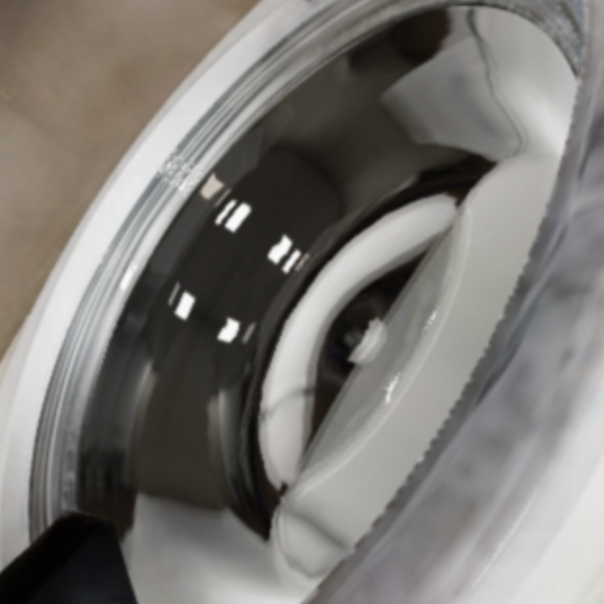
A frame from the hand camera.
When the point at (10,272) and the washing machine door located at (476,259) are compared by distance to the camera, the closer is the washing machine door located at (476,259).
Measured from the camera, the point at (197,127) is 441mm away.
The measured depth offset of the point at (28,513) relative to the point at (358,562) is 210mm.
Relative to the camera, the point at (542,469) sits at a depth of 63mm.
